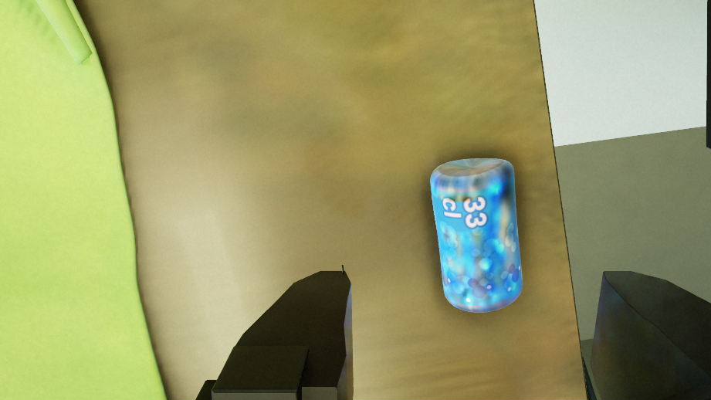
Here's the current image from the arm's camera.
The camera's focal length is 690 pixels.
1. Point (69,28) within 60 mm of the fingers' ends? Return JSON.
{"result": false}
2. Could you tell me how far to the left or right the blue cylinder is from the fingers in millimetres? Return JSON. Count right as positive.
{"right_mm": 6}
3. left/right + up/down from the gripper's centerline to point (108,97)
In millimetres, please. Return JSON. Positive means right and down.
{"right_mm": -90, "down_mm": -41}
4. Please find the distance between point (514,321) and the gripper's fingertips. In millimetres, please. Return JSON.
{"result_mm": 65}
5. What's the z-distance of the blue cylinder from the camera in millimetres? Return JSON.
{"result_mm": 176}
6. Along the tool's pointing axis, how far past the tip is point (108,97) in millimetres? Return JSON.
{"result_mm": 50}
